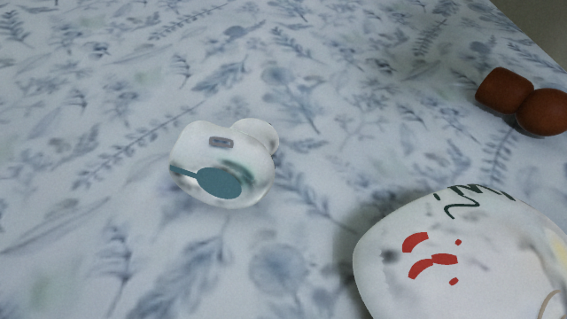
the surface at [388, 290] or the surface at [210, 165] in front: The surface at [388, 290].
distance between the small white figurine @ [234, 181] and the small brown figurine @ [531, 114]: 8.9 in.
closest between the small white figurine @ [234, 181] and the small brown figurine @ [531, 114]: The small white figurine.
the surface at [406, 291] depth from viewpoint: 4.8 in.
